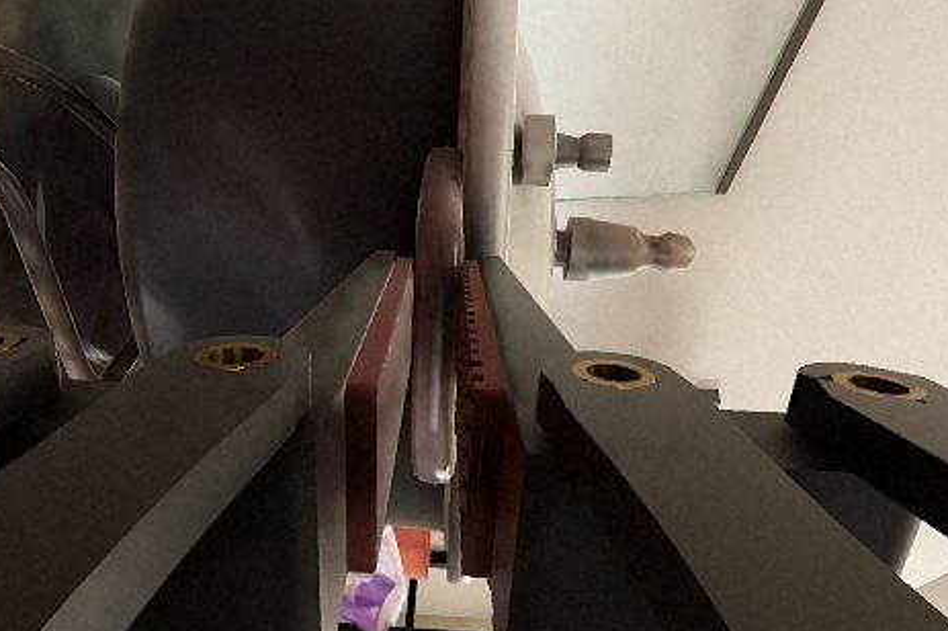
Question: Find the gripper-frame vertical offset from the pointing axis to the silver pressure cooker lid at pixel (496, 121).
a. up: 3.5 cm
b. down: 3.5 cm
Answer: a

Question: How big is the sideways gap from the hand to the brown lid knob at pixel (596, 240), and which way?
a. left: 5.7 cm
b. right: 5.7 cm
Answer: b

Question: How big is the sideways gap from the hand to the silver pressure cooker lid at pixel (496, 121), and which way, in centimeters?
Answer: Right: 1.2 cm.

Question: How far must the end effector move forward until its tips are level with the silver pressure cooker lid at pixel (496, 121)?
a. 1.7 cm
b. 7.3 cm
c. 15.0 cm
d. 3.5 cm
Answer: a

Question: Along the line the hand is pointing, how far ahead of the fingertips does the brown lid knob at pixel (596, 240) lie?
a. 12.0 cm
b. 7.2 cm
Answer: a

